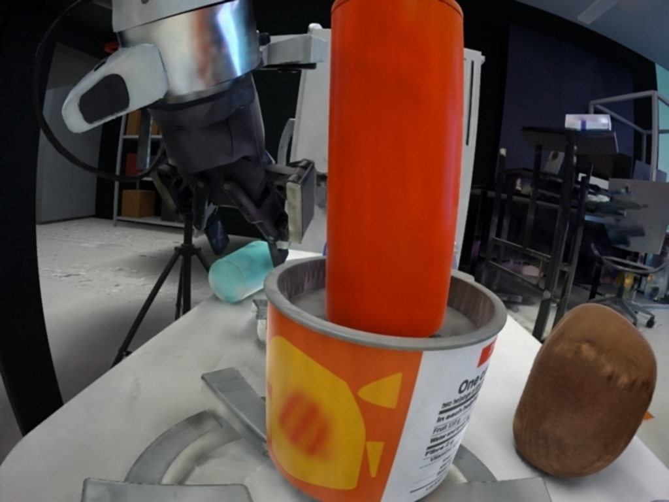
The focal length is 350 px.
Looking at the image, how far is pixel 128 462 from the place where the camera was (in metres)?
0.098

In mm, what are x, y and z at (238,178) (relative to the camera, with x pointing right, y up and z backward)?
(-69, 53, -240)

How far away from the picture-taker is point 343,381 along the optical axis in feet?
0.216

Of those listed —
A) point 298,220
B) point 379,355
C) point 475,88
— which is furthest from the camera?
point 475,88

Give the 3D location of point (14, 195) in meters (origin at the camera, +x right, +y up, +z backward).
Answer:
(-0.338, 0.059, -0.249)

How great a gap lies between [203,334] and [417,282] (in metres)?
0.187

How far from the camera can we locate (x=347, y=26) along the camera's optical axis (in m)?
0.067

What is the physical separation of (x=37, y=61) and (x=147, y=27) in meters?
0.091

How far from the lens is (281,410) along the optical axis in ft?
0.261

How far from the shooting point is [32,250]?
0.939 feet

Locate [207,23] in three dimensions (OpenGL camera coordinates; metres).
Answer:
(-0.066, 0.117, -0.143)

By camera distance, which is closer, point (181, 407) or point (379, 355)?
point (379, 355)

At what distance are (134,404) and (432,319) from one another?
140mm

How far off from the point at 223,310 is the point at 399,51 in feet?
0.811

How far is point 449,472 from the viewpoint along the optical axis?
0.360ft

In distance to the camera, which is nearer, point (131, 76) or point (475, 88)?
point (131, 76)

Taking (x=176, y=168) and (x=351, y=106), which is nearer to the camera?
(x=351, y=106)

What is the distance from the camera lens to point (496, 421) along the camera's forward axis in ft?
0.504

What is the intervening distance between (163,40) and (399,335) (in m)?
0.175

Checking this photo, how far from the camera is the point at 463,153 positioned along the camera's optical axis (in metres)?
0.520

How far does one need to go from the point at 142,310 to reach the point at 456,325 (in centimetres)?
77.6

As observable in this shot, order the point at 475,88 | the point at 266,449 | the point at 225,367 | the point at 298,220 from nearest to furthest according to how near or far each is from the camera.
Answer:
the point at 266,449 → the point at 225,367 → the point at 298,220 → the point at 475,88

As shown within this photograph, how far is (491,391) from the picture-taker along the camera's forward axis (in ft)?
0.606
